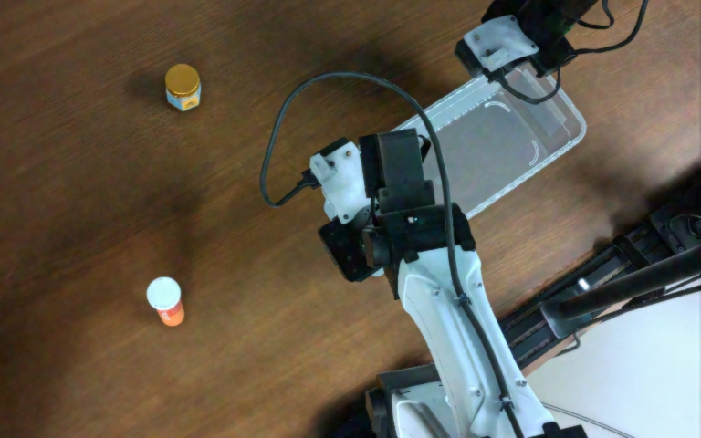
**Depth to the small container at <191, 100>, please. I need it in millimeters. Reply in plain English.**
The depth is 1058 mm.

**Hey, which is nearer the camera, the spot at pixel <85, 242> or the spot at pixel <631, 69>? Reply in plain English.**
Going with the spot at pixel <85, 242>.

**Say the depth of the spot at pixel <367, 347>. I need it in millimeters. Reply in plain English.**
Roughly 1028 mm from the viewpoint.

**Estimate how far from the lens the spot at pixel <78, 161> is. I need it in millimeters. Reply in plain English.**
Maybe 1044 mm.

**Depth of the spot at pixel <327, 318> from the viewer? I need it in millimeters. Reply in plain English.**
It's about 1031 mm away.

